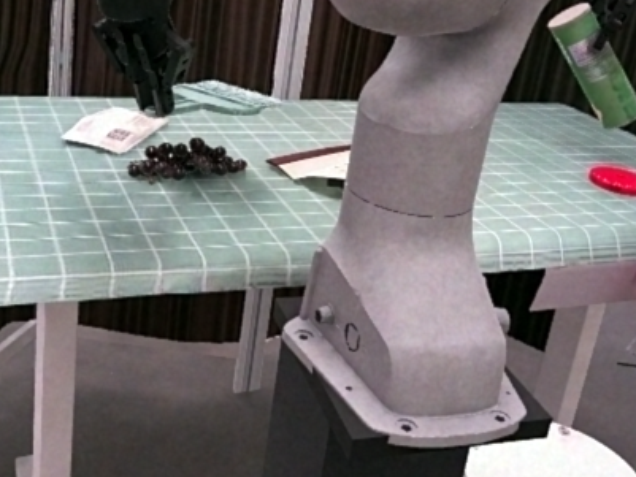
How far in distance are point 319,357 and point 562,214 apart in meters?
0.571

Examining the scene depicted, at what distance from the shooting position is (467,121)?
0.625 meters

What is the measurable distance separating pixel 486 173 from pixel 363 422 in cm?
70.6

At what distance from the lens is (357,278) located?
66.3cm

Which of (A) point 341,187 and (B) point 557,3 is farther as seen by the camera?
(B) point 557,3

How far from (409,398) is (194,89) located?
54.2cm

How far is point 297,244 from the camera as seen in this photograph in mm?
929

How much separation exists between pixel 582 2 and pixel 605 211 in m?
0.411

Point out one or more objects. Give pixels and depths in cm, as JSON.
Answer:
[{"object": "light green utensil", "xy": [241, 99], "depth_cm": 100.7}, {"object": "folding hand fan", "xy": [322, 165], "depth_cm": 115.3}, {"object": "green chips can", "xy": [586, 67], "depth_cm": 131.0}]

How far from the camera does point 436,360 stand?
624 millimetres

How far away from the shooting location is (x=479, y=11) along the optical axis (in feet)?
1.917

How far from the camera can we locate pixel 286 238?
0.940 metres

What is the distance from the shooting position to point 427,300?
0.639 meters

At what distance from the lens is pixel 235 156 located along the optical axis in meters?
1.169

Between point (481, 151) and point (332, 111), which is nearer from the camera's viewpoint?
point (481, 151)

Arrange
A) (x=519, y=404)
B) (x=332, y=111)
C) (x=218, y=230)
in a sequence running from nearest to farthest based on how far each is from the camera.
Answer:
(x=519, y=404), (x=218, y=230), (x=332, y=111)

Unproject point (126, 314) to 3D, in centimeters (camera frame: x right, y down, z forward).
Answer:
(-41.4, 16.3, 179.6)

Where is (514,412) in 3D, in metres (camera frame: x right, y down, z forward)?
(0.154, 0.135, 0.660)
